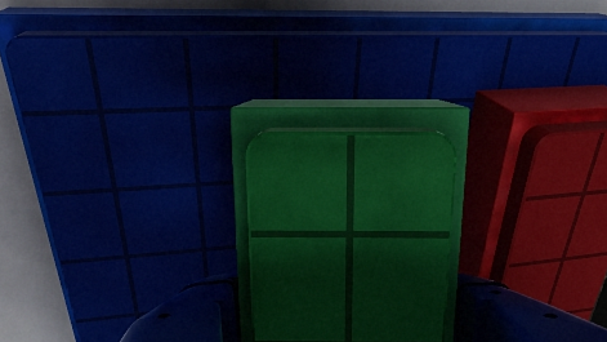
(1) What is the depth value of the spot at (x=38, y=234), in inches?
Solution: ~4.5 in
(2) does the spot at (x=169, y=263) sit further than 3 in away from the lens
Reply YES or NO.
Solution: YES
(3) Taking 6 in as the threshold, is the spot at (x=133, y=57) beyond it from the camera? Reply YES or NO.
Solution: NO
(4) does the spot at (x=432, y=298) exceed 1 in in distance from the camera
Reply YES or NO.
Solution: YES
